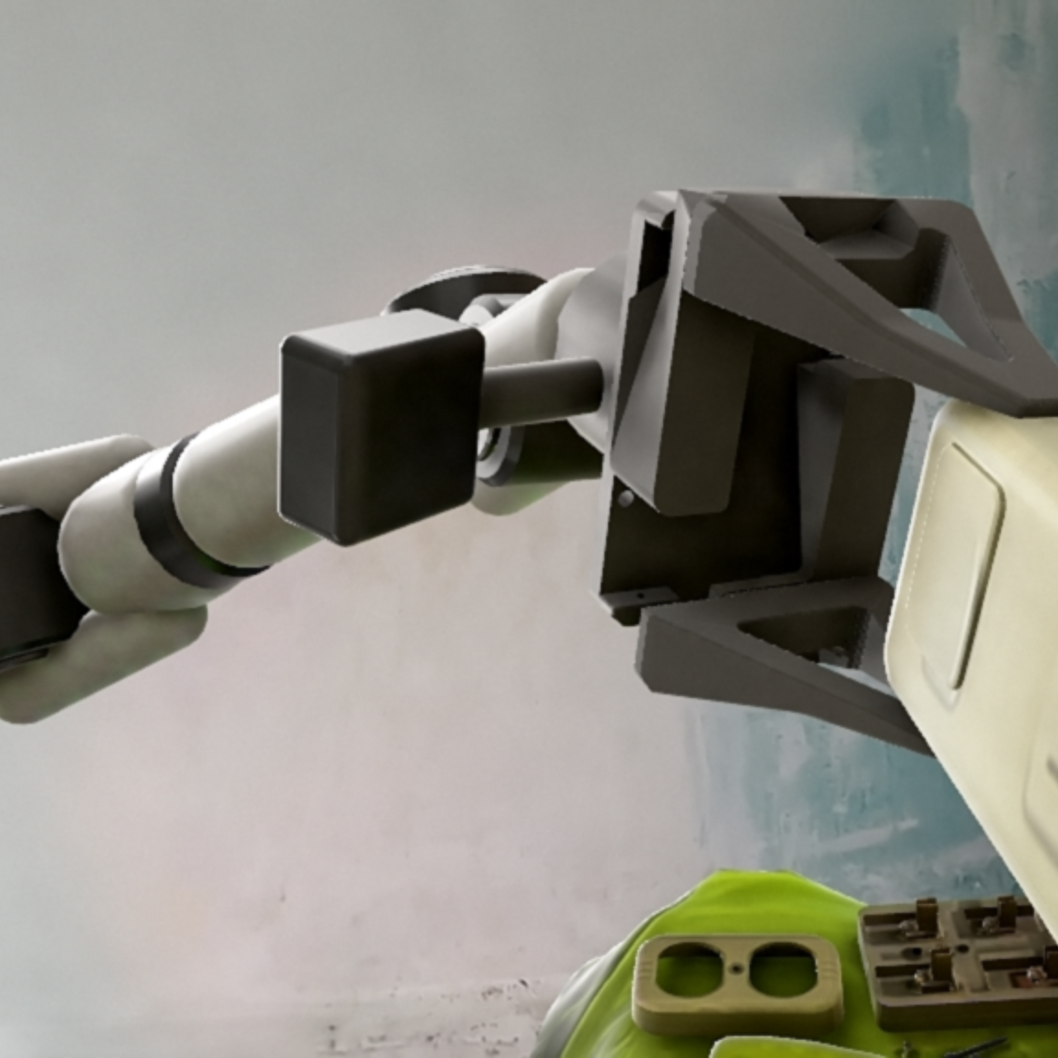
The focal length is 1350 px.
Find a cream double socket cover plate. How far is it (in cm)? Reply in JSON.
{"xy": [825, 1011], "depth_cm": 53.6}
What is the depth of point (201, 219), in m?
1.49
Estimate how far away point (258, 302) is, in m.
1.52
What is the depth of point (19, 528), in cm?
58.0
